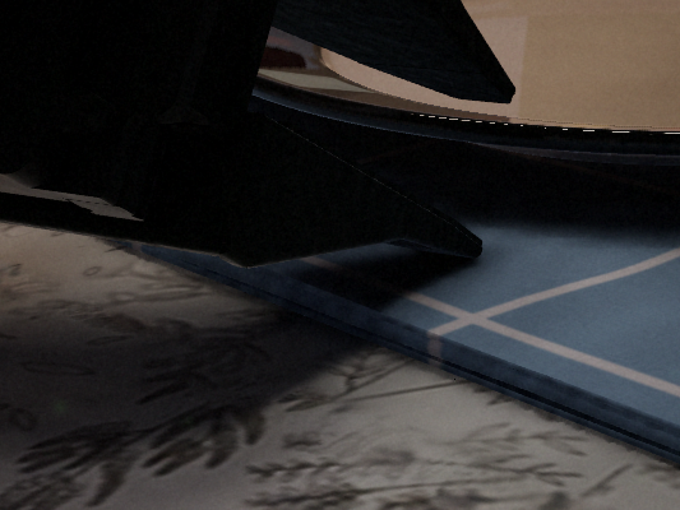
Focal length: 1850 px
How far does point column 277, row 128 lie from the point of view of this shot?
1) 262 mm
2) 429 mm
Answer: 1)
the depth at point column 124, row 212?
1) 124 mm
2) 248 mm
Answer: 2)
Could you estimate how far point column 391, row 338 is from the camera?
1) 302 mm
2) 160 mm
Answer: 1)
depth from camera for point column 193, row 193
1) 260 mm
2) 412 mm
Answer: 1)
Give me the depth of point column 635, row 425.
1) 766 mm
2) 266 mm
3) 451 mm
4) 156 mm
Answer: 2)
